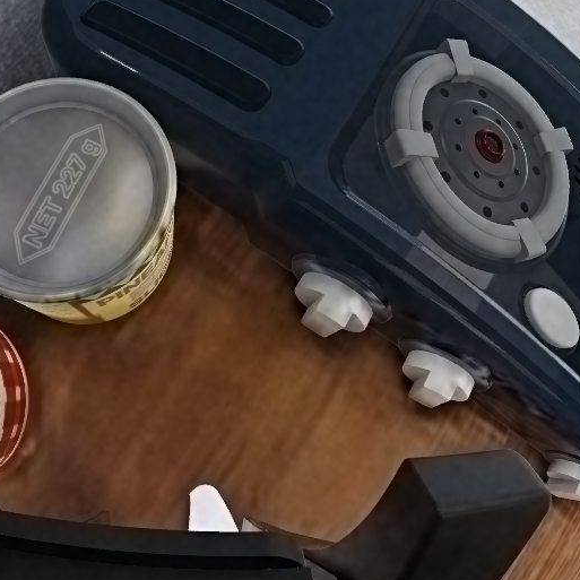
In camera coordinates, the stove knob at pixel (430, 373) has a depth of 15.2 cm.
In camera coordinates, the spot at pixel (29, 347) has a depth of 14.6 cm.
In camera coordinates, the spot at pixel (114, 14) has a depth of 13.0 cm.
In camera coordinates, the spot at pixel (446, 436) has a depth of 17.9 cm.
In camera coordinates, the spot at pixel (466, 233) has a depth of 14.2 cm.
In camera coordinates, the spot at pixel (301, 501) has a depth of 16.1 cm.
